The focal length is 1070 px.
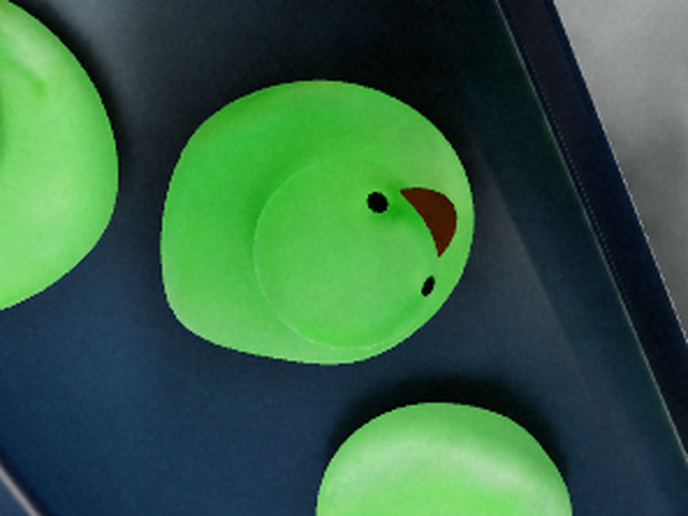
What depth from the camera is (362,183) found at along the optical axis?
0.151 metres

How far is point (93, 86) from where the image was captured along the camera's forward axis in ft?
0.595

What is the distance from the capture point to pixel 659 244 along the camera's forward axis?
0.185 meters

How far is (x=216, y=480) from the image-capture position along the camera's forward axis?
22.0 centimetres

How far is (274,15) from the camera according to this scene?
177mm

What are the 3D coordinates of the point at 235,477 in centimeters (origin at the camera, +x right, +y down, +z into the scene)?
(-2.2, 4.5, 21.9)

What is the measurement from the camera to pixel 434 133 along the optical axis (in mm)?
169

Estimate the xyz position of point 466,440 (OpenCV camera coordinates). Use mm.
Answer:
(22, 32, 184)

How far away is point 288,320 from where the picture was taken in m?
0.155

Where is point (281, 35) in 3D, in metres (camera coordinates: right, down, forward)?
(-0.009, -0.035, 0.178)

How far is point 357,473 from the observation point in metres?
0.193

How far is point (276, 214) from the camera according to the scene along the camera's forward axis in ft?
0.500
